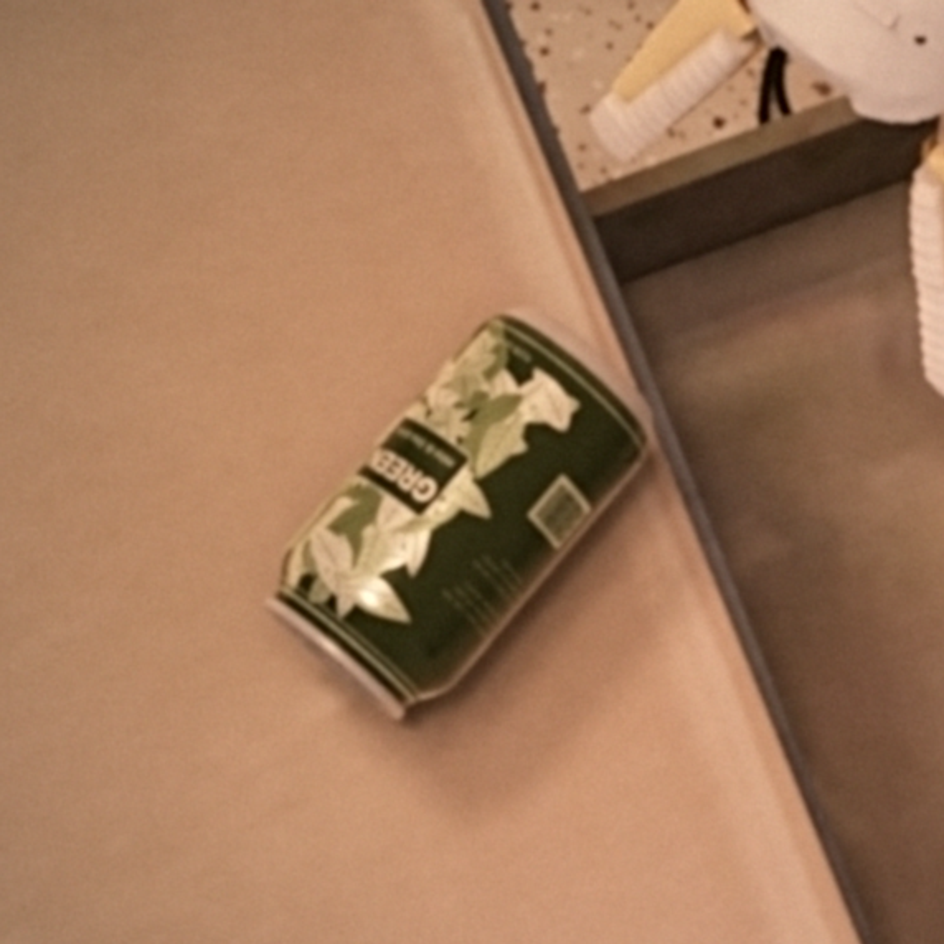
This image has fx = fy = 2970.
the green can width across: 6.5 centimetres
length of the green can: 12.8 centimetres
measured depth of the green can: 87.9 centimetres
